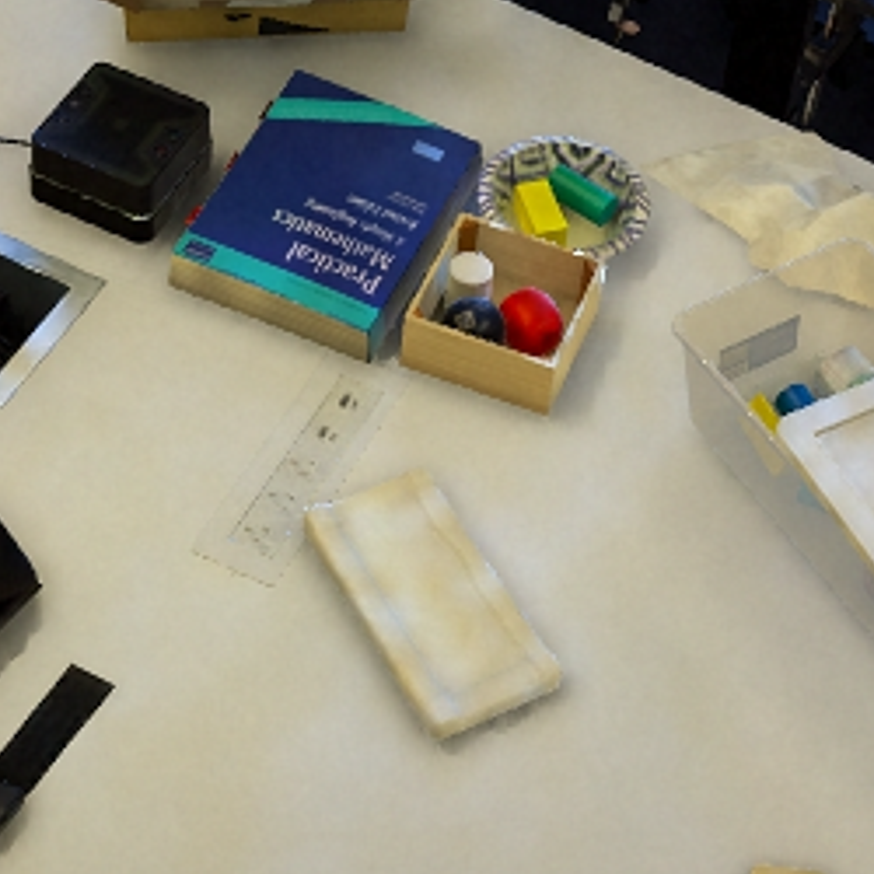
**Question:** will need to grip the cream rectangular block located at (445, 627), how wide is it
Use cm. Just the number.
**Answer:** 11

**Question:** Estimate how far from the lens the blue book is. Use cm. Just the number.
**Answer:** 231

